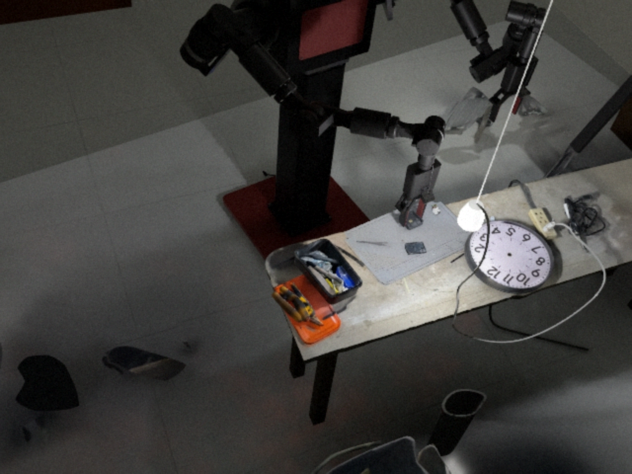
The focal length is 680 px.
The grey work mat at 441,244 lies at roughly 2.04 meters from the camera.
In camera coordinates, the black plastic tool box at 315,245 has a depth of 1.95 meters.
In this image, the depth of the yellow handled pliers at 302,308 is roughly 1.81 meters.
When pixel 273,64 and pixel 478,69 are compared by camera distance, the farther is pixel 478,69.
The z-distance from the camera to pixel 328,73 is 2.18 meters.
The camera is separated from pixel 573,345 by 2.49 meters.
